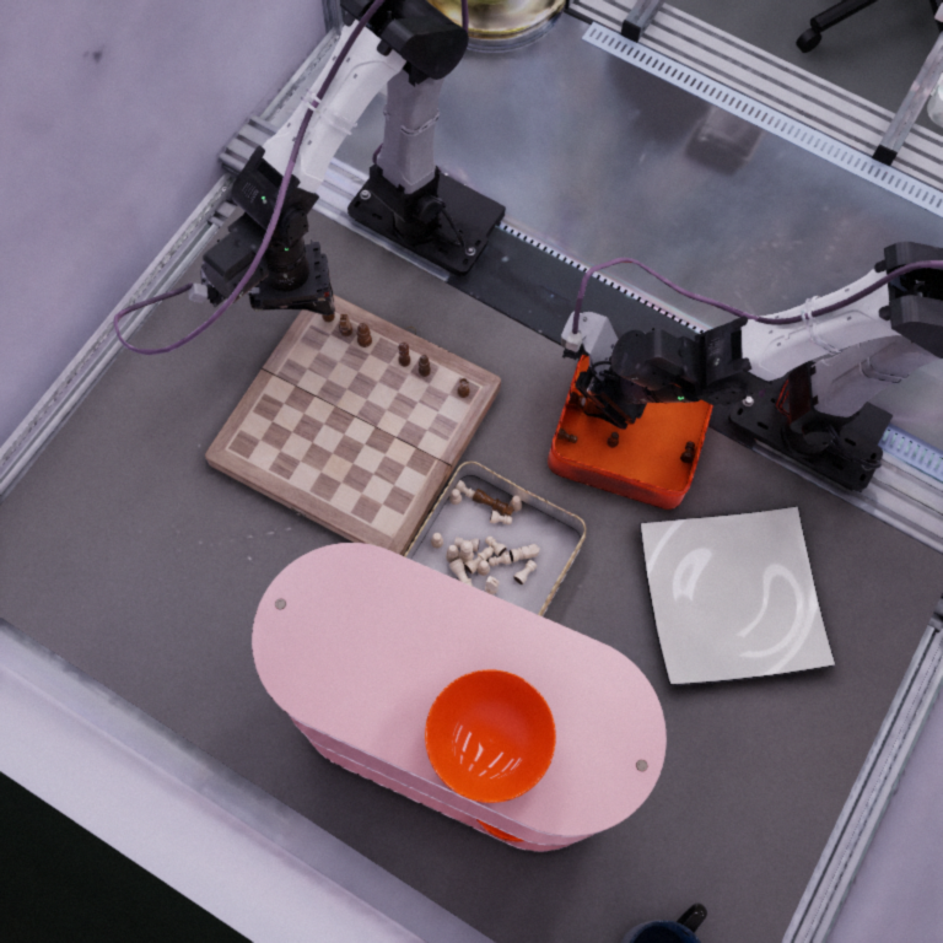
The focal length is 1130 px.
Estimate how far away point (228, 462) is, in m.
1.473
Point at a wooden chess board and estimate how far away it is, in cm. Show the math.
Location: (344, 452)
Edge pixels: (298, 515), (407, 326)
Span in the image = √((407 − 298)² + (515 − 326)²) = 218 px
Physical span ≈ 30.1 cm
Depth = focal length × physical span / span in the image = 1130 × 30.1 / 218 = 156.0 cm
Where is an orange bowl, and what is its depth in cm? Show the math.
Location: (488, 752)
Edge pixels: (490, 669), (490, 802)
Span in the image = 802 − 669 = 133 px
Physical span ≈ 11.2 cm
Depth = focal length × physical span / span in the image = 1130 × 11.2 / 133 = 95.2 cm
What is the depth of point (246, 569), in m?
1.449
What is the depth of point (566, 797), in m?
1.008
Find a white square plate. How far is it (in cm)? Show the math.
Location: (726, 592)
Edge pixels: (650, 607), (815, 583)
Span in the image = √((815 − 650)² + (607 − 583)²) = 167 px
Physical span ≈ 21.4 cm
Depth = focal length × physical span / span in the image = 1130 × 21.4 / 167 = 144.8 cm
